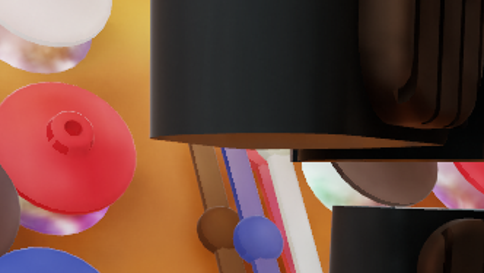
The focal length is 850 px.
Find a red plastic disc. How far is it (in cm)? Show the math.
Position in the image: (47, 137)
Edge pixels: (30, 84), (96, 221)
Size in the image = √((96 - 30)² + (221 - 84)²) = 152 px
True size ≈ 2.5 cm
Depth = focal length · true size / size in the image = 850 · 2.5 / 152 = 14.0 cm
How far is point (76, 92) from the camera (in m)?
0.142
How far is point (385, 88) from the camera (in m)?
0.044
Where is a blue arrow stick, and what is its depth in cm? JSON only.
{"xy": [261, 250], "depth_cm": 14.7}
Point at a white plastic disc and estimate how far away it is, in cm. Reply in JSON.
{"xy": [45, 25], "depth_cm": 14.6}
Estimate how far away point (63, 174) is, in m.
0.133
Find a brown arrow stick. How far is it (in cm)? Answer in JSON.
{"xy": [216, 205], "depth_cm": 15.3}
